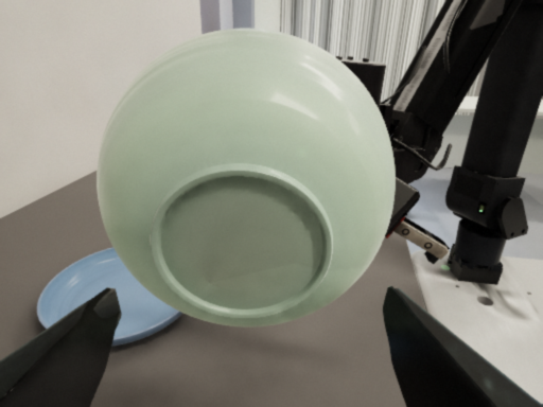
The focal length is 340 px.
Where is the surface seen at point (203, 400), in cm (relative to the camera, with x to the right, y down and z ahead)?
(-6.6, 19.1, 33.1)

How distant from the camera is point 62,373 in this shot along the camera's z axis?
0.236 feet

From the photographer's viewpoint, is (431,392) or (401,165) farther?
(401,165)

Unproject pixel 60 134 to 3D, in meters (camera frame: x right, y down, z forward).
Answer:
(-0.490, -0.162, 0.795)

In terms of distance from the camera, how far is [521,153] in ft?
1.370

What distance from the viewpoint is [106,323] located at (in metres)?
0.090

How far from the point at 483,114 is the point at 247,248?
16.57 inches

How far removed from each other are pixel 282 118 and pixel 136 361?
1.190 ft

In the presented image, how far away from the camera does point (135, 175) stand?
4.38 inches

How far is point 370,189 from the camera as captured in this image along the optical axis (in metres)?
0.118

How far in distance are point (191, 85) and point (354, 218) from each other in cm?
6.9

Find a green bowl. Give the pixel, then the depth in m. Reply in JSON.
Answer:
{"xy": [259, 178], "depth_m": 0.105}

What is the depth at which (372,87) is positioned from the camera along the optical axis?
0.288 metres

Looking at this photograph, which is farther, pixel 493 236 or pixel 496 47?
pixel 493 236

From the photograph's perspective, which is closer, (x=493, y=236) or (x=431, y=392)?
(x=431, y=392)

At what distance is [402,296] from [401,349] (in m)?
0.013

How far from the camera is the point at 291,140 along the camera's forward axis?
0.105 m

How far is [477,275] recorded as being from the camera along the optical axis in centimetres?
48.9
